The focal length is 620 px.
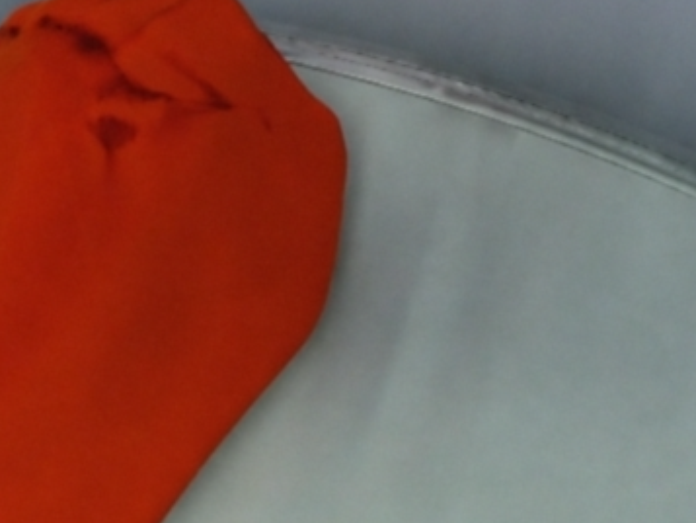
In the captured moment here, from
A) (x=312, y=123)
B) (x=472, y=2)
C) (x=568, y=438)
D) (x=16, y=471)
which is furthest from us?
(x=472, y=2)

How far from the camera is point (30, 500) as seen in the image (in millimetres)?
195

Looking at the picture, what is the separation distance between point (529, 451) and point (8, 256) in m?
0.22

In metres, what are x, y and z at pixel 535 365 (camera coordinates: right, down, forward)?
(0.077, 0.041, 0.242)

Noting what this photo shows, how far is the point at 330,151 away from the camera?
0.851 ft

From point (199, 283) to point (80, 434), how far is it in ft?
0.24

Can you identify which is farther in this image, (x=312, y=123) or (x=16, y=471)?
(x=312, y=123)

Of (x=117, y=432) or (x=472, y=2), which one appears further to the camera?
(x=472, y=2)

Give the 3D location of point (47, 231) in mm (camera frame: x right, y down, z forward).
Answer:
(-120, -14, 229)

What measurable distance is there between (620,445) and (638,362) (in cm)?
3.6

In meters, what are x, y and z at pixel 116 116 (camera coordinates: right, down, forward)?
(-0.097, -0.064, 0.247)

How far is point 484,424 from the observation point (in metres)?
0.23

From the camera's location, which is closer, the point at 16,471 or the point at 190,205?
the point at 16,471

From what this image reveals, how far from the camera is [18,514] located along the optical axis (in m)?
0.19

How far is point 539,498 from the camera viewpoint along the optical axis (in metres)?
0.22

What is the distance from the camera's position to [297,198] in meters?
0.25

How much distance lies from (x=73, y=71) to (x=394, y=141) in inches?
6.09

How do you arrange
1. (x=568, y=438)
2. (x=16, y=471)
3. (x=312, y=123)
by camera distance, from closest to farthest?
1. (x=16, y=471)
2. (x=568, y=438)
3. (x=312, y=123)

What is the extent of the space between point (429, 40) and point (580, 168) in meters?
0.14

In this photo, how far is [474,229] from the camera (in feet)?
0.89

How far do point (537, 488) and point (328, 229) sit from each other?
13.2 centimetres

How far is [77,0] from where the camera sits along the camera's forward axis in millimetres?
282

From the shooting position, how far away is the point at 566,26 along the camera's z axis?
0.31 metres
